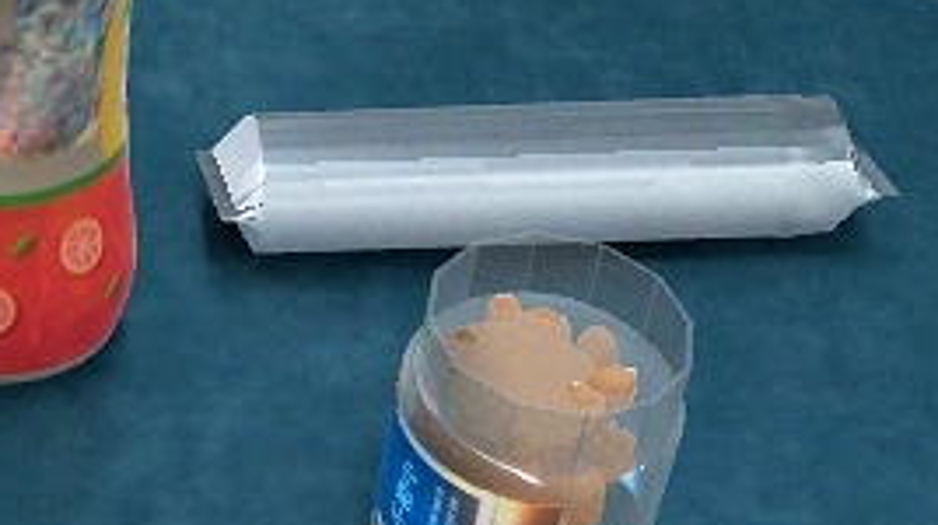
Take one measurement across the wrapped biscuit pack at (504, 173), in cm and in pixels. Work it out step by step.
Physical span ~ 19.1 cm
Opposite edges: (206, 183), (874, 162)
Apparent span = sqrt((874 - 206)**2 + (183 - 162)**2) = 668 px
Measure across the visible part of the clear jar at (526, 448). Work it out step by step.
Physical span ~ 6.4 cm
Opposite edges: (388, 414), (664, 483)
Apparent span = sqrt((664 - 388)**2 + (483 - 414)**2) = 284 px
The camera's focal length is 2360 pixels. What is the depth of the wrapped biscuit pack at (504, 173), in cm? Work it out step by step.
Distance from the camera = focal length * physical span / apparent span = 2360 * 19.1 / 668 = 67.5 cm
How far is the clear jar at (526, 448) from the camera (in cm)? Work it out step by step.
Distance from the camera = focal length * physical span / apparent span = 2360 * 6.4 / 284 = 53.2 cm
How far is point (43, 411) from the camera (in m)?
0.594
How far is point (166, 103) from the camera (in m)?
0.694
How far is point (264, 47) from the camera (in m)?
0.722
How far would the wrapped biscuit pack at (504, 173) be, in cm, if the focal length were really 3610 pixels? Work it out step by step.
Distance from the camera = focal length * physical span / apparent span = 3610 * 19.1 / 668 = 103.2 cm
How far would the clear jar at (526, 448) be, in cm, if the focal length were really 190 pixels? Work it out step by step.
Distance from the camera = focal length * physical span / apparent span = 190 * 6.4 / 284 = 4.3 cm
